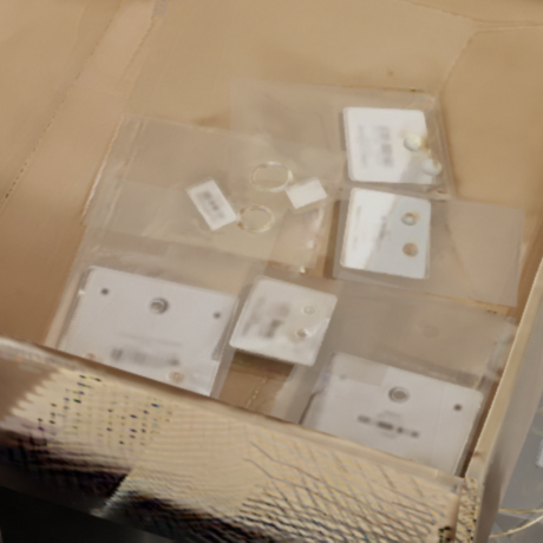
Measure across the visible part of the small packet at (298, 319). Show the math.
Actual span ≈ 5.9 cm
Opposite edges: (234, 303), (397, 344)
Span in pixels = √((397 - 234)² + (344 - 303)²) = 168 px
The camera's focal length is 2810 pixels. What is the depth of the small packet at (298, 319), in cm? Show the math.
Depth = focal length · actual span / span in pixels = 2810 · 5.9 / 168 = 98.7 cm
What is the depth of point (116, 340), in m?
0.967
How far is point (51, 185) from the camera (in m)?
1.023
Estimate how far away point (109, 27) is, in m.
1.086
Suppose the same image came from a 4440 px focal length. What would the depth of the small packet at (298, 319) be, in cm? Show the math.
Depth = focal length · actual span / span in pixels = 4440 · 5.9 / 168 = 155.9 cm
